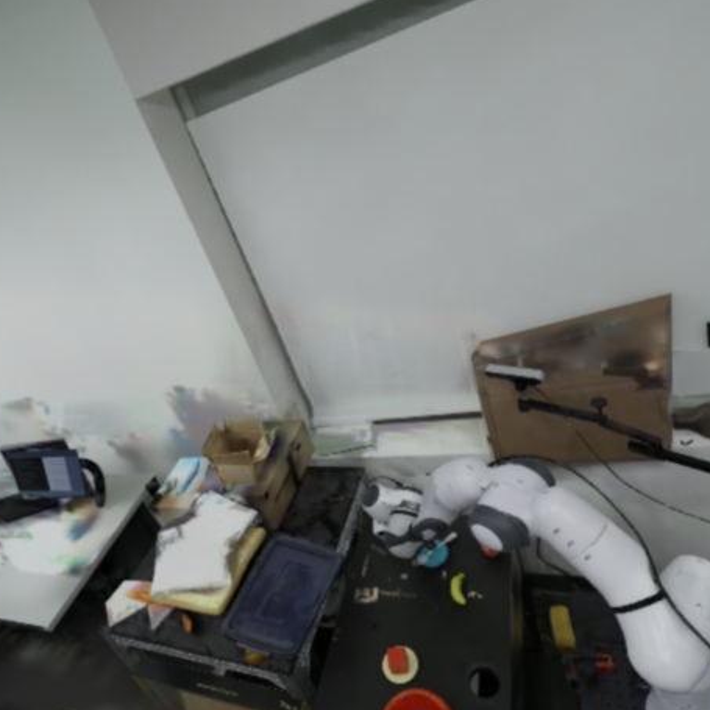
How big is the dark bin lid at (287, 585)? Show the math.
True size ≈ 37.7 cm
Edge pixels: (254, 652), (310, 540)
Apparent size = √((310 − 254)² + (652 − 540)²) = 125 px
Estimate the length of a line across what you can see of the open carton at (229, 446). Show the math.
True size ≈ 22.9 cm
Edge pixels: (207, 438), (265, 460)
Apparent size = √((265 − 207)² + (460 − 438)²) = 62 px
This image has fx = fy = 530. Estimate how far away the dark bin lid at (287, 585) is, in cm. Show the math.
Depth = focal length × true size / apparent size = 530 × 37.7 / 125 = 159.8 cm
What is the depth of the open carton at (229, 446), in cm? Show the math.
Depth = focal length × true size / apparent size = 530 × 22.9 / 62 = 195.8 cm
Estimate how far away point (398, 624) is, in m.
1.530
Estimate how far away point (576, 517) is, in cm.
97.3
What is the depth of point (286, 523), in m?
1.912
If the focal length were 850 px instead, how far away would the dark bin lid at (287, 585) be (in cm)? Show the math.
Depth = focal length × true size / apparent size = 850 × 37.7 / 125 = 256.4 cm
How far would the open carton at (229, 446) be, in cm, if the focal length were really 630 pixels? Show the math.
Depth = focal length × true size / apparent size = 630 × 22.9 / 62 = 232.7 cm
